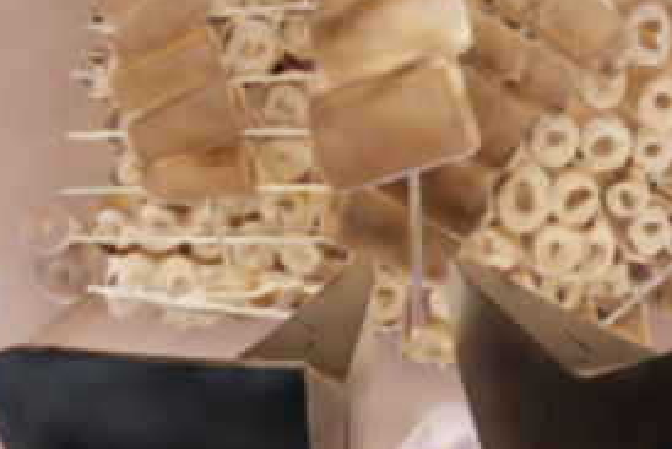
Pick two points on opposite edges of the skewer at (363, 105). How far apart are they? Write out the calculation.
Actual size ~ 3.7 cm
Edge pixels: (306, 109), (467, 100)
Size in the image = sqrt((467 - 306)**2 + (109 - 100)**2) = 161 px
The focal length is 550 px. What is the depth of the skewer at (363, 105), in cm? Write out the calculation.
Distance from the camera = focal length * actual size / size in the image = 550 * 3.7 / 161 = 12.6 cm
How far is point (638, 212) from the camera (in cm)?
17.1
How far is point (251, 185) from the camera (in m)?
0.184
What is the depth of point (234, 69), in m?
0.184
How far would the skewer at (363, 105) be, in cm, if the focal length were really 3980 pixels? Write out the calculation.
Distance from the camera = focal length * actual size / size in the image = 3980 * 3.7 / 161 = 91.5 cm
